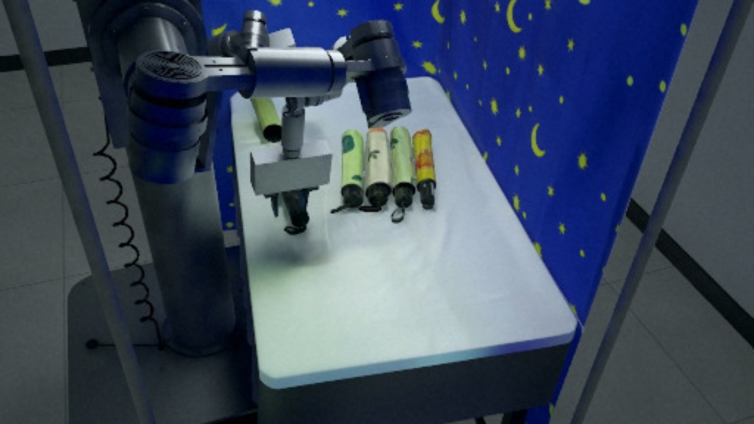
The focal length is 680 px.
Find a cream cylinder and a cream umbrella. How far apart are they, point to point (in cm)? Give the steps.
Cream cylinder: at (377, 153), depth ≈ 159.5 cm
Cream umbrella: at (374, 200), depth ≈ 150.6 cm
Difference across the image ≈ 11.2 cm
Depth difference = 159.5 − 150.6 = 8.9 cm
Total distance = √(difference across the image² + depth difference²) = √(11.2² + 8.9²) = 14.3 cm
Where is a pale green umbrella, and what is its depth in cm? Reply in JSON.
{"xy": [405, 190], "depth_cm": 151.4}
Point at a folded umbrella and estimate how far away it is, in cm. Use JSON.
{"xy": [351, 198], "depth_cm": 149.4}
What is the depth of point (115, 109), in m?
1.090
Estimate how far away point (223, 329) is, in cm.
159.5
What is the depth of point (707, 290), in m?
2.356
